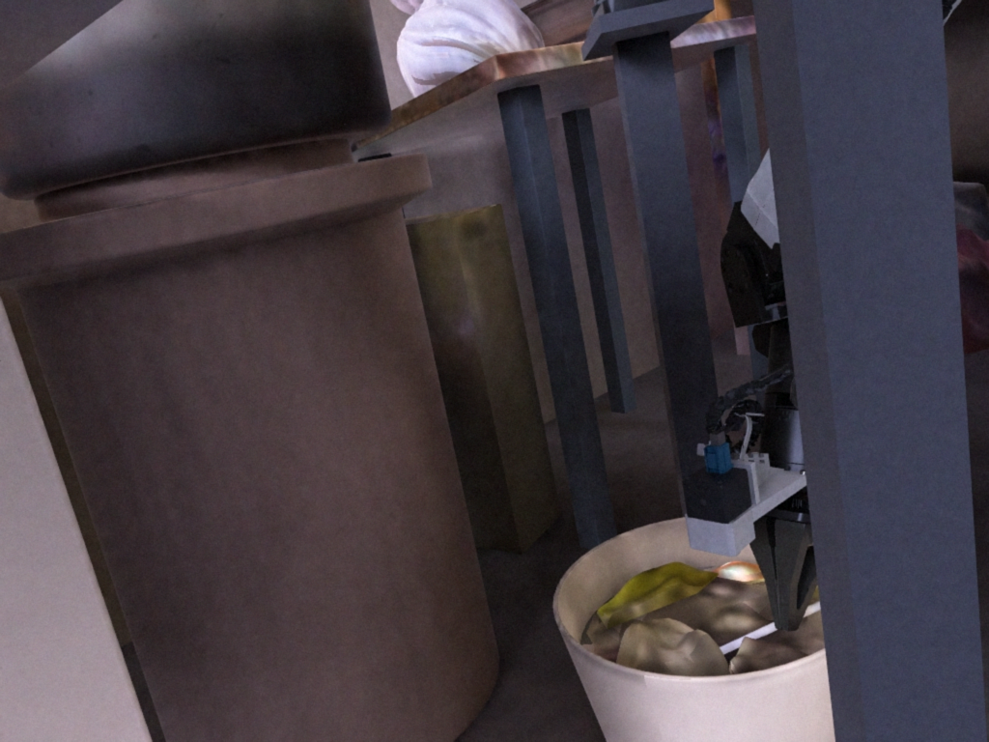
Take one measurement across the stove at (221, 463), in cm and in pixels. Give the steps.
True size ~ 27.5 cm
Edges: (80, 484), (449, 431)
Size in pixels = sqrt((449 - 80)**2 + (484 - 431)**2) = 373 px
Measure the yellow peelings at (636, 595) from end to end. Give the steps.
True size ~ 8.8 cm
Edges: (597, 611), (701, 570)
Size in pixels = sqrt((701 - 597)**2 + (611 - 570)**2) = 112 px
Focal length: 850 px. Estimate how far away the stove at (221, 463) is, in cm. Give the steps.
Distance = focal length * true size / size in pixels = 850 * 27.5 / 373 = 62.7 cm
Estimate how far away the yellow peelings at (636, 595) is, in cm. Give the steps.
Distance = focal length * true size / size in pixels = 850 * 8.8 / 112 = 66.8 cm
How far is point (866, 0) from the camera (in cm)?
24.7
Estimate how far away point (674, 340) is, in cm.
74.3
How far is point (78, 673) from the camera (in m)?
0.22
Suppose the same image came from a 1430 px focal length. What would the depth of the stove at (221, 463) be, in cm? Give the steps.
Distance = focal length * true size / size in pixels = 1430 * 27.5 / 373 = 105.4 cm
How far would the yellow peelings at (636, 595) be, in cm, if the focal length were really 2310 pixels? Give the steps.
Distance = focal length * true size / size in pixels = 2310 * 8.8 / 112 = 181.5 cm
